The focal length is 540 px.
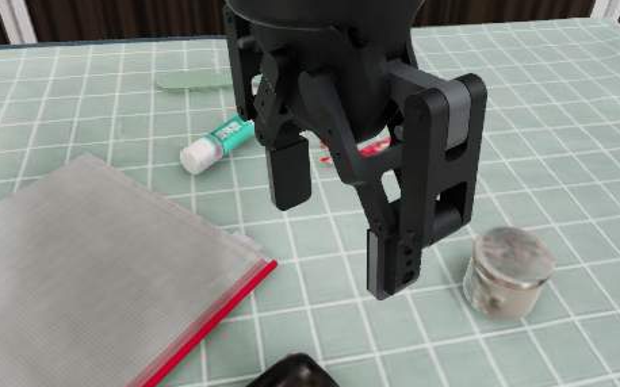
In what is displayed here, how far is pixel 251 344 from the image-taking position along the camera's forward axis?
0.38 meters

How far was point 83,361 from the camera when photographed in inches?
14.28

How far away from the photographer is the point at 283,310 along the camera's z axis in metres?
0.40

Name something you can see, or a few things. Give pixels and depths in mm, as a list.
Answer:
- round container (515, 306): 387 mm

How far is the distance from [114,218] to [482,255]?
0.30 m

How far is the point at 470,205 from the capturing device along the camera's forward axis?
0.19 metres

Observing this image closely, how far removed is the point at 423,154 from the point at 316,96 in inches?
1.89

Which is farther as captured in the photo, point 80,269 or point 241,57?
point 80,269

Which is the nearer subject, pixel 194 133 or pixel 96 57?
pixel 194 133

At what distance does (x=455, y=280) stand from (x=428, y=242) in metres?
0.26

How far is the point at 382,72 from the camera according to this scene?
0.18 m

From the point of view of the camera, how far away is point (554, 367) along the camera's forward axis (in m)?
0.37

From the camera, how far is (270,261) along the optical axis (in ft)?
1.42

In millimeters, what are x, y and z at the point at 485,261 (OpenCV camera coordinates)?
(124, 49, 382)

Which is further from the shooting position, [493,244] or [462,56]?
[462,56]

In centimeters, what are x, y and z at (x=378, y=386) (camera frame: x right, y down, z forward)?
(4.5, 12.8, 35.8)

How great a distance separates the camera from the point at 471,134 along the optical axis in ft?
0.57

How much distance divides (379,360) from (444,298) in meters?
0.08
